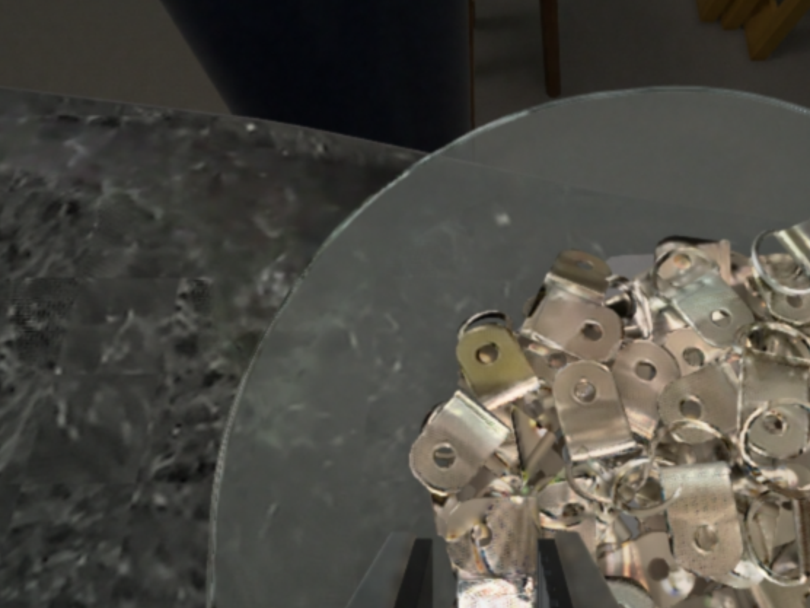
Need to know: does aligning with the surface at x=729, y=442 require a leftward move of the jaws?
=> No
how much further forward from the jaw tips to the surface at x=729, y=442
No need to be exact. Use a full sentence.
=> Ignoring sideways offset, the surface at x=729, y=442 is ahead of the fingertips along the gripper's axis by 2 cm.
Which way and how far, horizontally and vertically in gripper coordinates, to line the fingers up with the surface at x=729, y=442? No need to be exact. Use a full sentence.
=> To center the surface at x=729, y=442 on the tool axis, the gripper moves 5 cm right and 2 cm up.
